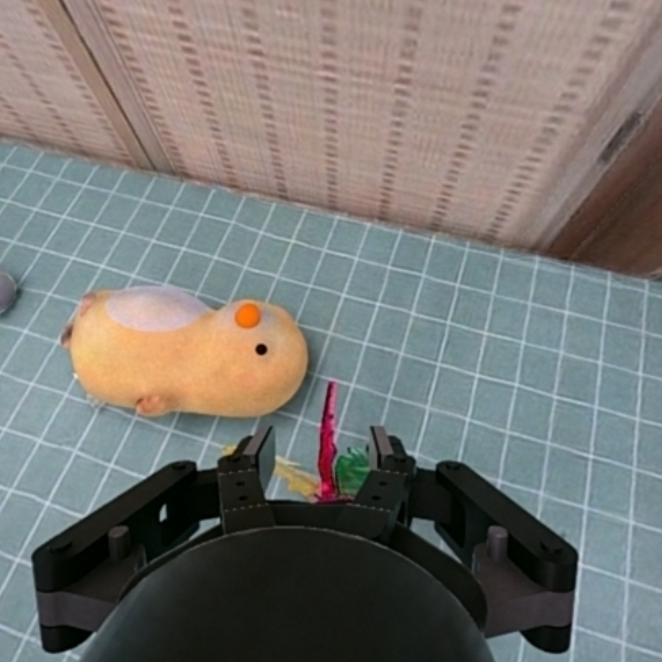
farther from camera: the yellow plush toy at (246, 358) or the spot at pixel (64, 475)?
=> spot at pixel (64, 475)
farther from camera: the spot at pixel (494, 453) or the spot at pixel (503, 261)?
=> spot at pixel (503, 261)
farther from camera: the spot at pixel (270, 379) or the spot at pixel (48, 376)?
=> spot at pixel (48, 376)
